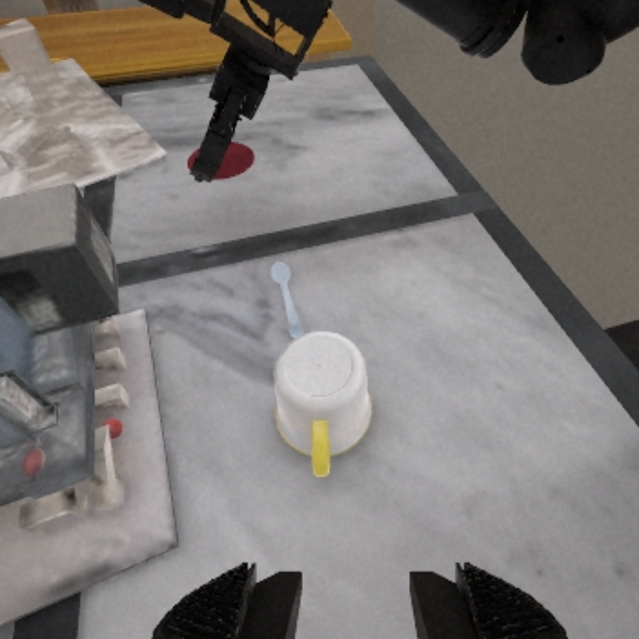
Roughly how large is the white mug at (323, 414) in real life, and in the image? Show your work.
Physical span ≈ 12.8 cm
Endpoints: (319, 331), (326, 475)
Span in the image = √((326 - 319)² + (475 - 331)²) = 144 px
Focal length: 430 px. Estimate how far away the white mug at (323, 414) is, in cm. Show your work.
Depth = focal length · physical span / span in the image = 430 · 12.8 / 144 = 38.2 cm
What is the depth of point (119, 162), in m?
0.760
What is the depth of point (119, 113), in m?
0.876
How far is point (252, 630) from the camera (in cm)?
13.1
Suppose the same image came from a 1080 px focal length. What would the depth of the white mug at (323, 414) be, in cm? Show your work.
Depth = focal length · physical span / span in the image = 1080 · 12.8 / 144 = 96.0 cm
